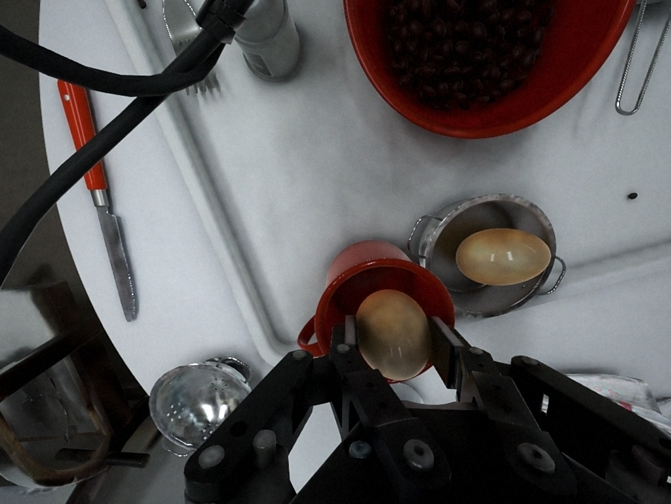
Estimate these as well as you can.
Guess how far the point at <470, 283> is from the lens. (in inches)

9.8 inches

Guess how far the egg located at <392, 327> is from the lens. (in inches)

5.5 inches

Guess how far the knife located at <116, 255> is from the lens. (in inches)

9.7 inches

